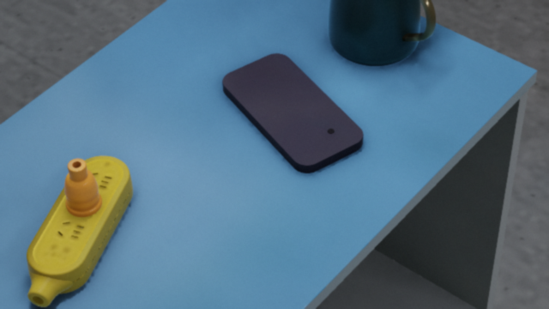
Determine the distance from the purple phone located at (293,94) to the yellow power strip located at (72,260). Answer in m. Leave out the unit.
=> 0.31
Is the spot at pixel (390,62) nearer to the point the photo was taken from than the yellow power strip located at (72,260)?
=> No
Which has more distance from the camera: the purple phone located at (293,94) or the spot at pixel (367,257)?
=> spot at pixel (367,257)
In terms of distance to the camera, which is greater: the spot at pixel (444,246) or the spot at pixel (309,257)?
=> spot at pixel (444,246)
